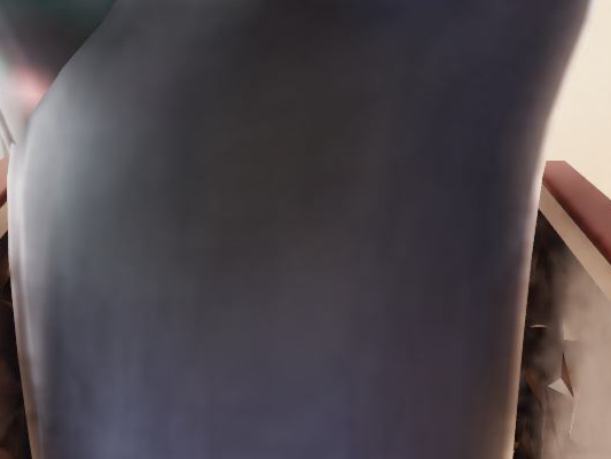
The z-distance from the camera to the point at x=449, y=256 is 4.3 centimetres.
In terms of distance to the camera, between the point at x=516, y=228 and the point at x=561, y=147 the larger belongs to the point at x=561, y=147.
The z-distance from the camera to the point at x=376, y=396 is 4.5 centimetres.
Going straight from the point at x=376, y=396 to the point at x=561, y=147 covers 28.2 centimetres.
The segment joining the point at x=190, y=17 and the point at x=449, y=256 has a length of 2.0 centimetres.
The point at x=604, y=163 has a depth from the camera of 29.6 centimetres.
The point at x=190, y=17 lies at roughly 3.9 centimetres from the camera.
